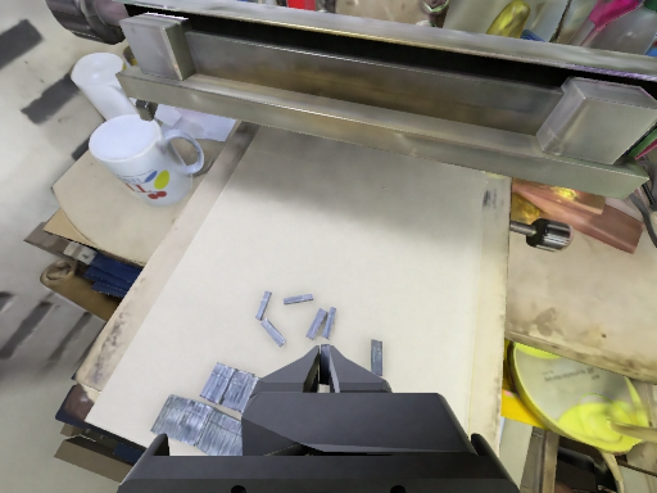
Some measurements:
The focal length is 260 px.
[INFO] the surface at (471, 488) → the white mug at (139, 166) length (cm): 40.9
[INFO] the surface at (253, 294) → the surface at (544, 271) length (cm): 38.5
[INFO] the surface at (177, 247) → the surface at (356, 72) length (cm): 21.4
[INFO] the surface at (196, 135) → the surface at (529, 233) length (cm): 52.0
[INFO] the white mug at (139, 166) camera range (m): 0.321
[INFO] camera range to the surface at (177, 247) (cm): 24.2
